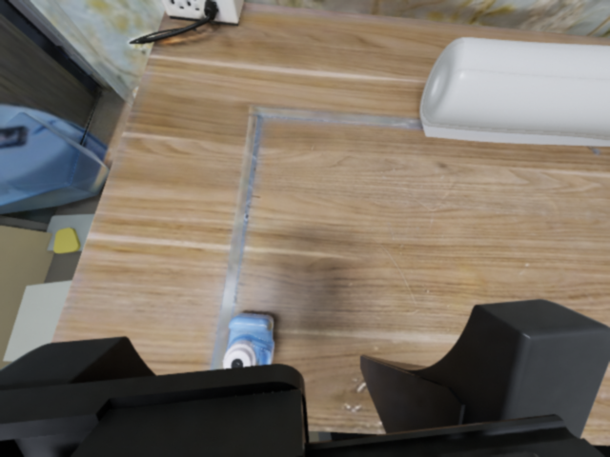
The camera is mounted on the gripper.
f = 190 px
Should you shift left or right to be lined up with pixel <166, 341>?
Answer:
Left.
What's the left/right, up/down, in/out move that gets the jaws onto pixel <354, 221> in metres?
Answer:
Right by 0.084 metres, up by 0.070 metres and forward by 0.176 metres.
Project the fingertip-to-pixel <166, 341> vector onto the approach axis: how long is it in metres?
Answer:
0.108 metres.
